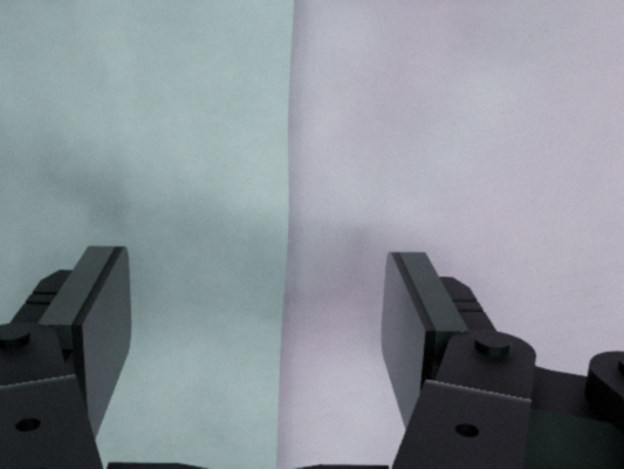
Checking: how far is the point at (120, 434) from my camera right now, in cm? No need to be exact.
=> 19 cm.
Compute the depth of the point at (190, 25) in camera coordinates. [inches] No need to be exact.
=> 6 in.
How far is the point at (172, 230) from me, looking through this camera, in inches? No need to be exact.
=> 7 in.
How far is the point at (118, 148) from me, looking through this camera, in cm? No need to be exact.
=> 16 cm.
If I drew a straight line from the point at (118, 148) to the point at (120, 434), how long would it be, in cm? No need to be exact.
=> 7 cm.
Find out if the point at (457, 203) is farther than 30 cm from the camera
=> No.
